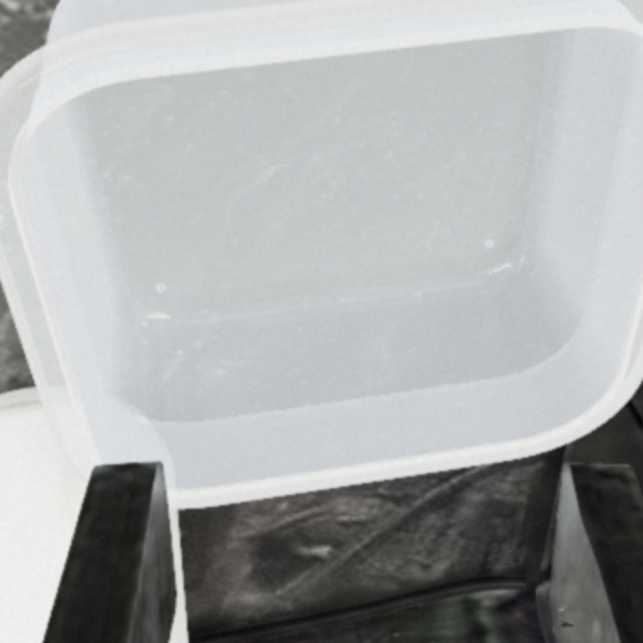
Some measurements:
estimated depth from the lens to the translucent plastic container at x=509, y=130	29.1 centimeters
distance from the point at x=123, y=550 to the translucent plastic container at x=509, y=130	21.0 centimeters
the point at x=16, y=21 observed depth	24.6 centimeters
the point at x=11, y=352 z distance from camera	32.9 centimeters
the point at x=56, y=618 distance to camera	10.1 centimeters
